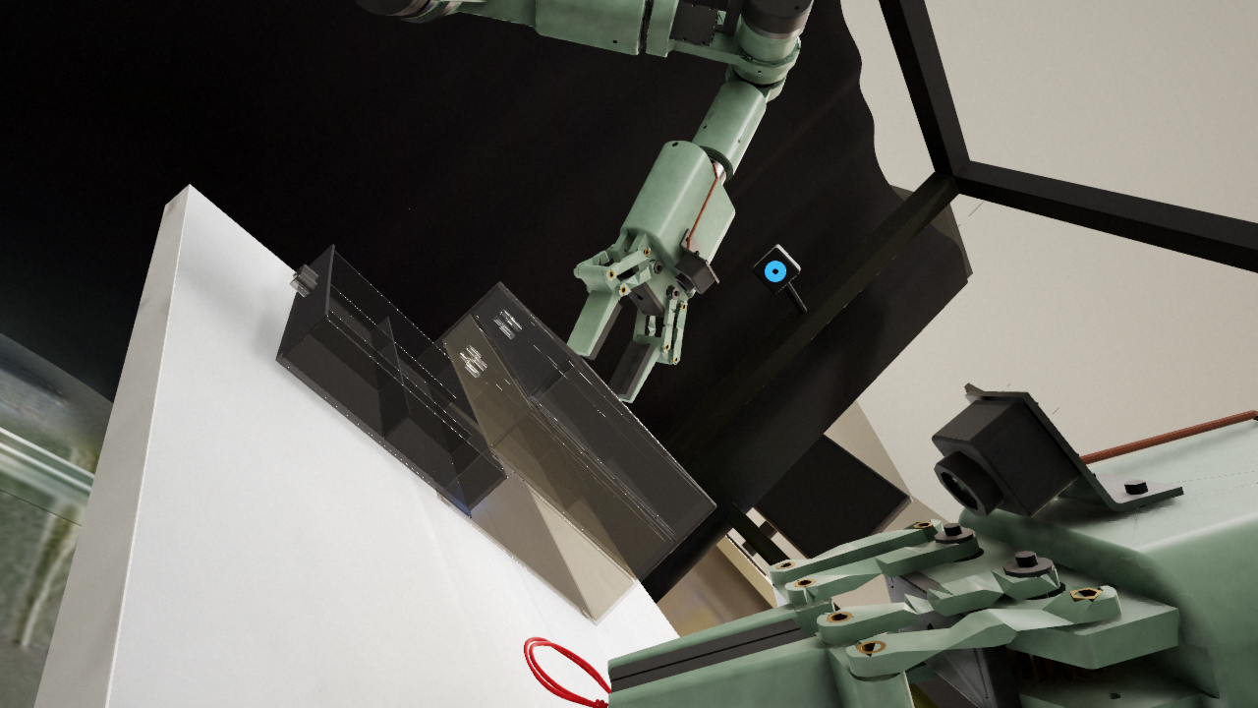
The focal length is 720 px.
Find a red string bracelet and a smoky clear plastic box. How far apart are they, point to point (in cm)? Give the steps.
Red string bracelet: at (557, 687), depth ≈ 18.7 cm
Smoky clear plastic box: at (569, 509), depth ≈ 39.9 cm
Difference across the image ≈ 1.4 cm
Depth difference = 39.9 - 18.7 = 21.2 cm
Straight-line distance = √(difference across the image² + depth difference²) = √(1.4² + 21.2²) = 21.2 cm
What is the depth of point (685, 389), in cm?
189.7
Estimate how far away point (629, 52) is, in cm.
65.8
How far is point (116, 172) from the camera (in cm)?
117.8
